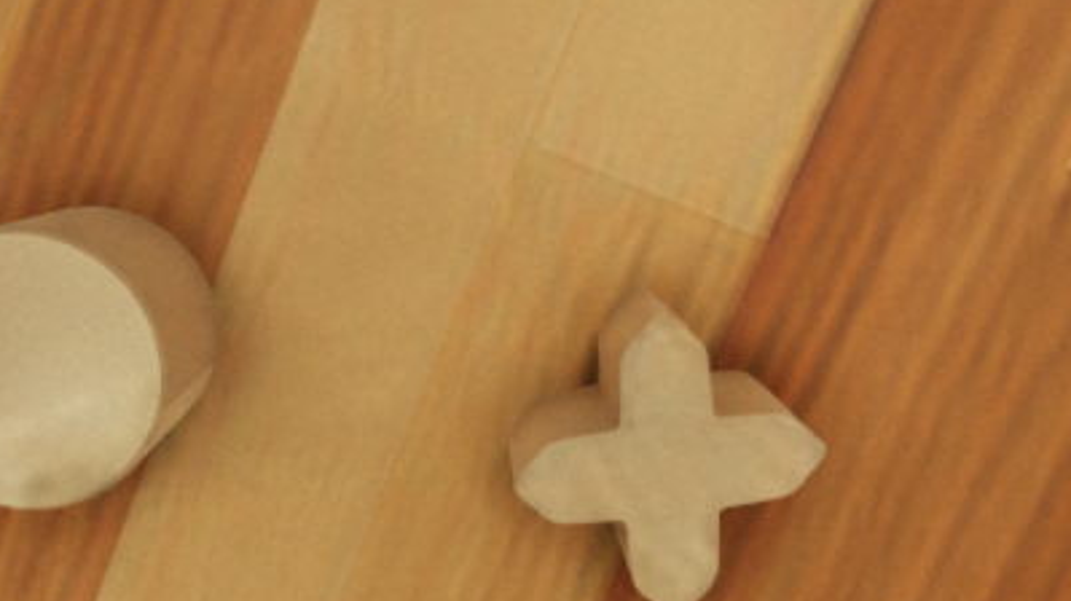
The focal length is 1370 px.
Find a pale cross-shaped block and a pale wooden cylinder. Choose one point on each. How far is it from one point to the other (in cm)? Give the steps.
Pale cross-shaped block: at (718, 427), depth ≈ 14.4 cm
Pale wooden cylinder: at (46, 344), depth ≈ 13.6 cm
Offset in the image plane ≈ 6.9 cm
Depth offset = 14.4 - 13.6 = 0.8 cm
Straight-line distance = √(offset in the image plane² + depth offset²) = √(6.9² + 0.8²) = 6.9 cm
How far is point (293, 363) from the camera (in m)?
0.167
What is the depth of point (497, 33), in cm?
16.0
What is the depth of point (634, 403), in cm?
14.3
